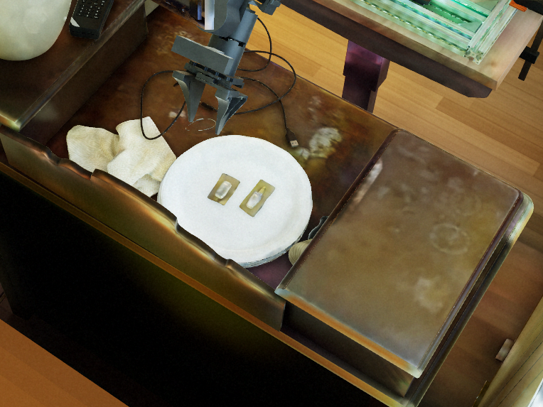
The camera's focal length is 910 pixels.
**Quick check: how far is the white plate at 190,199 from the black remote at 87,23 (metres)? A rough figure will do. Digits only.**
0.4

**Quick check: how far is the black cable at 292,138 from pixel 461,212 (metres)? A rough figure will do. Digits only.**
0.4

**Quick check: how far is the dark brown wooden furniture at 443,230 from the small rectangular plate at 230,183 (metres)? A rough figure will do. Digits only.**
0.4

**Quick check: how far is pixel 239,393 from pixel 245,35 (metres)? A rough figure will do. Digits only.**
0.8

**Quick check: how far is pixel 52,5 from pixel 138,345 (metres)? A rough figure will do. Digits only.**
0.8

